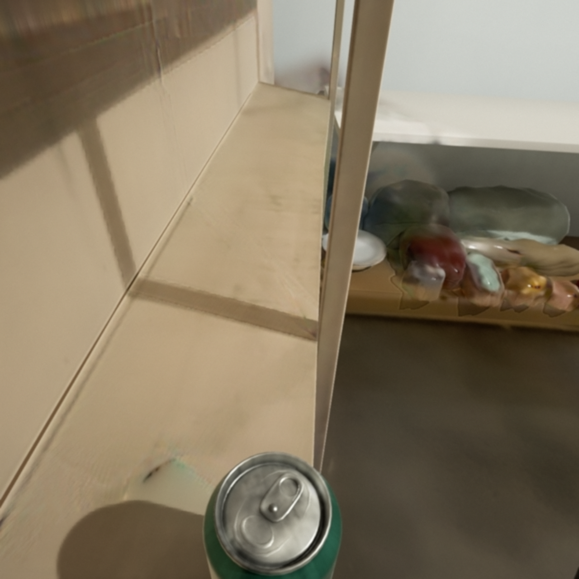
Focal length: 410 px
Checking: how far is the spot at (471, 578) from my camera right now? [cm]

101.7 centimetres.

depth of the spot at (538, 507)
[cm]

115.4 centimetres.

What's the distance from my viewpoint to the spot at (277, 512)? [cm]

19.0 centimetres.

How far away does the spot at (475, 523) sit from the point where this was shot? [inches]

44.0 inches.

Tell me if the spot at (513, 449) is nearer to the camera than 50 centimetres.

No.

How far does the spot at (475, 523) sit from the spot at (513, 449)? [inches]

11.4 inches.

